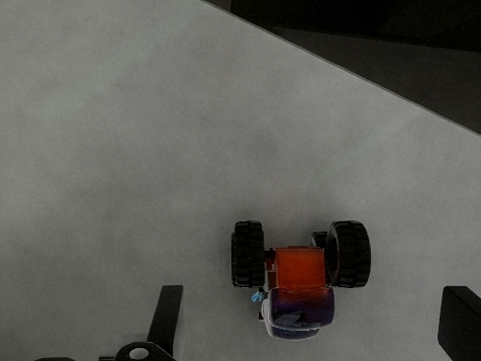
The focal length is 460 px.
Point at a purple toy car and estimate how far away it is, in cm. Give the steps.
Position in the image: (313, 264)
Opposite edges: (231, 280), (367, 280)
Span in pixels = 367 - 231 = 136 px
Actual span ~ 5.3 cm
Depth = focal length * actual span / span in pixels = 460 * 5.3 / 136 = 17.9 cm
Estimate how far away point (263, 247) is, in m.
0.179
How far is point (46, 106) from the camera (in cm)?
23.4
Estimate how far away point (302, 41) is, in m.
0.949
